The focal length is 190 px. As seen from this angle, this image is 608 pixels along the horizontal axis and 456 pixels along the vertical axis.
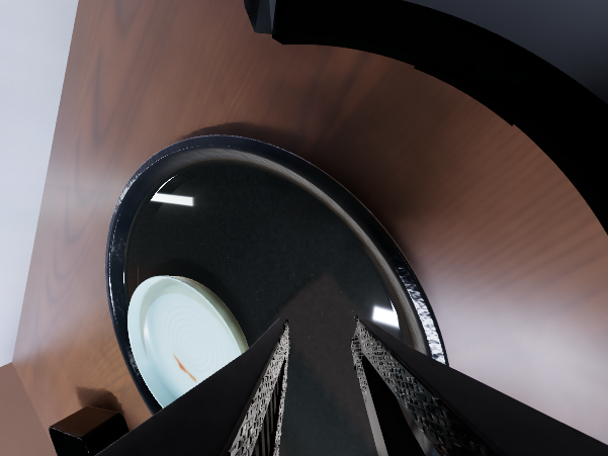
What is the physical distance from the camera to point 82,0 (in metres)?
0.217

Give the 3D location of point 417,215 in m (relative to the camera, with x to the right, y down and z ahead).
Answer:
(0.074, -0.008, 0.118)

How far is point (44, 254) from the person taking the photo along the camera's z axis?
0.380 m

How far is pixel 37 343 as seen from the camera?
0.483 m

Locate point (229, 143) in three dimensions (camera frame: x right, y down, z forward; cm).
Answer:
(-5.2, -6.1, 13.3)

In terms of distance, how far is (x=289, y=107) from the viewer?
140 millimetres

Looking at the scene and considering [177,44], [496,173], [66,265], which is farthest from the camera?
[66,265]

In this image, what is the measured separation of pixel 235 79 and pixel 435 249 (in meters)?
0.200

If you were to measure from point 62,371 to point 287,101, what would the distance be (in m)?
0.741

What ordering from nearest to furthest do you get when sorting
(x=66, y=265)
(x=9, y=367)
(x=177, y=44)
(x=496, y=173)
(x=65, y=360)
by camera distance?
1. (x=496, y=173)
2. (x=177, y=44)
3. (x=66, y=265)
4. (x=65, y=360)
5. (x=9, y=367)

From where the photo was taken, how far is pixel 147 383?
0.796 feet

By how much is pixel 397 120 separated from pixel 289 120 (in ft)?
0.247

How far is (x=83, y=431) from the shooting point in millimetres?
319

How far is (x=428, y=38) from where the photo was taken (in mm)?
12

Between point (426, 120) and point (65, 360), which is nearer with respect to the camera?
point (426, 120)

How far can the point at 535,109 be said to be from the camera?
11 millimetres

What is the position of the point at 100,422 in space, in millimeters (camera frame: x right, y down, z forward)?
(-342, 328, 331)

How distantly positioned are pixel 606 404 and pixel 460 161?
15.0 cm

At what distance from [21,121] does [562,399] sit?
605mm

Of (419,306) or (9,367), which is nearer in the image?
(419,306)

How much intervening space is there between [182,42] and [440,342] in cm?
30.2

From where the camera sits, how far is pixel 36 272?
411mm
